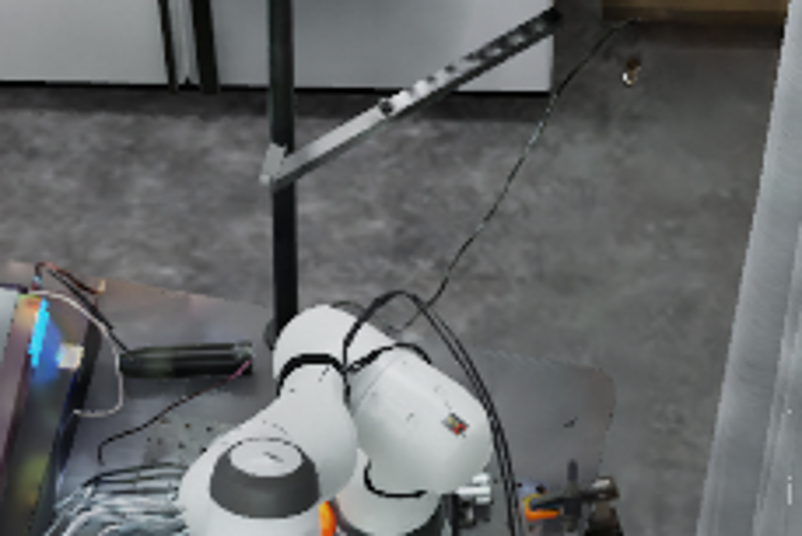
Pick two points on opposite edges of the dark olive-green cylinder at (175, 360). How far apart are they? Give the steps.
Real size ~ 15.0 cm
Opposite edges: (119, 363), (251, 358)
Size in pixels = sqrt((251 - 119)**2 + (363 - 358)**2) = 132 px
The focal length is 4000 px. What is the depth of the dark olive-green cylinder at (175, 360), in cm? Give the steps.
Distance = focal length * real size / size in pixels = 4000 * 15.0 / 132 = 454.5 cm
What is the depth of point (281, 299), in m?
4.491
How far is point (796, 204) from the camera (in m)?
4.464
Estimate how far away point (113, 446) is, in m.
4.487
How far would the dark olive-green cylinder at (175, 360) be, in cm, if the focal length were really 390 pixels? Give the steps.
Distance = focal length * real size / size in pixels = 390 * 15.0 / 132 = 44.3 cm
